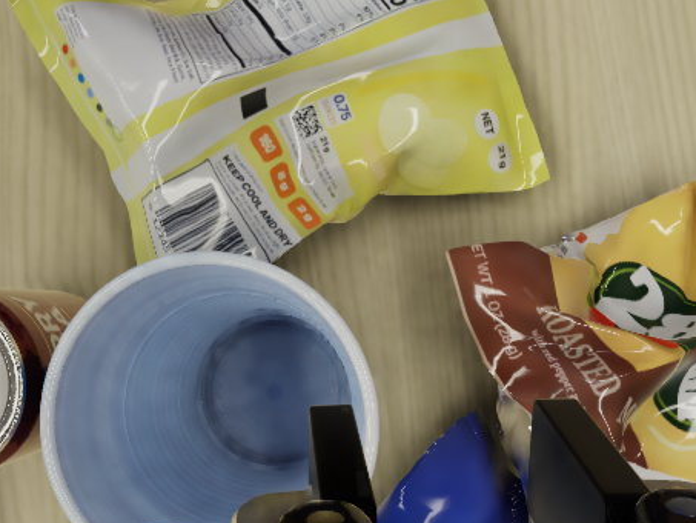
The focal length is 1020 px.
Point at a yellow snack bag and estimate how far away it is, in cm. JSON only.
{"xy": [200, 120], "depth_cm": 32.9}
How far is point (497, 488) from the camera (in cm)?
35.5
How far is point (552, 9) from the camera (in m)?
0.367
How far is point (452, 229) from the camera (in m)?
0.375
